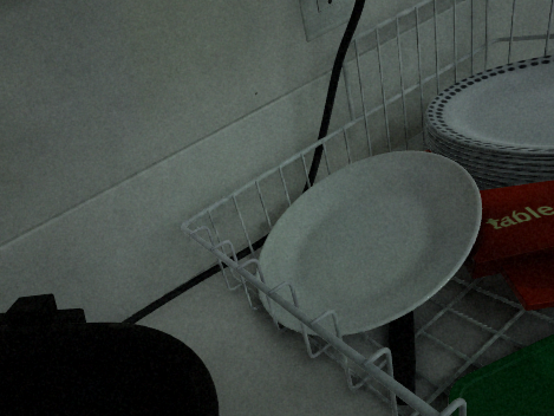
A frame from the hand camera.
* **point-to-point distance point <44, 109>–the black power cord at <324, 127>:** 0.308 m
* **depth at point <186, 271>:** 0.489 m
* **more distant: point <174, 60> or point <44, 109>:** point <174, 60>
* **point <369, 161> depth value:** 0.476 m
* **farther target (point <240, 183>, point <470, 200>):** point <240, 183>
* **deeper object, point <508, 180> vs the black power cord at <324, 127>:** the black power cord at <324, 127>
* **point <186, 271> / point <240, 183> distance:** 0.128 m
